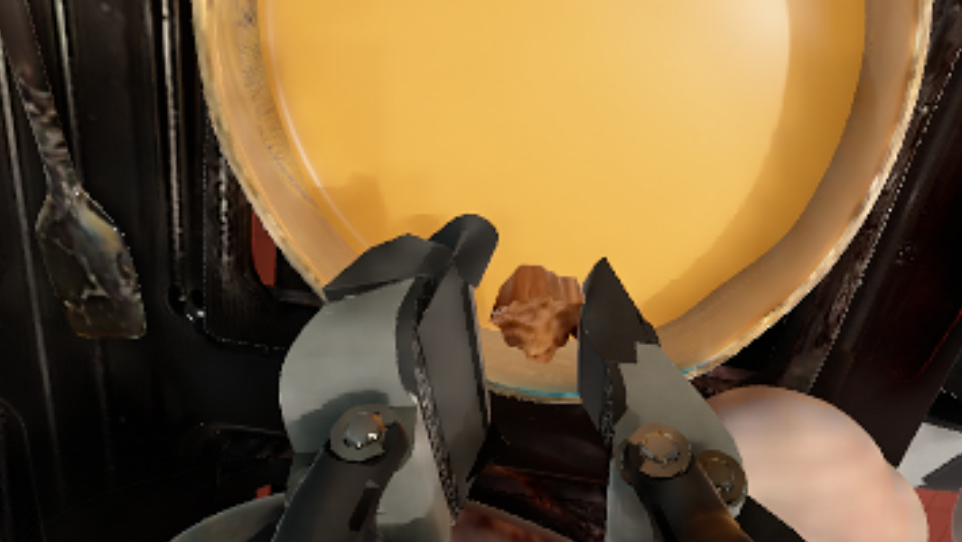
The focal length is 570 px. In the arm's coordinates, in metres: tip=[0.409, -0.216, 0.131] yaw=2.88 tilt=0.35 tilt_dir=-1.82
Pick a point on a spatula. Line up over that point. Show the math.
Spatula: pixel (98, 261)
Where the gripper would land: (541, 208)
Gap right in the image ≈ -0.203 m
Gap up in the image ≈ -0.032 m
Image right, in the arm's axes = (cos(yaw), sin(yaw)) = (cos(2.88), sin(2.88)) = (-0.966, 0.259)
Image up, in the arm's axes = (-sin(yaw), cos(yaw)) = (-0.259, -0.966)
Move = gap right · image right + gap up · image up = -0.203 · (-0.966, 0.259) + (-0.032) · (-0.259, -0.966) = (0.204, -0.022) m
New position = tip + move = (0.409, -0.216) + (0.204, -0.022) = (0.613, -0.238) m
Distance to move = √(0.204² + (-0.022)²) = 0.205 m
Already lined up (within 0.02 m)? 0.205 ≥ 0.02, so no
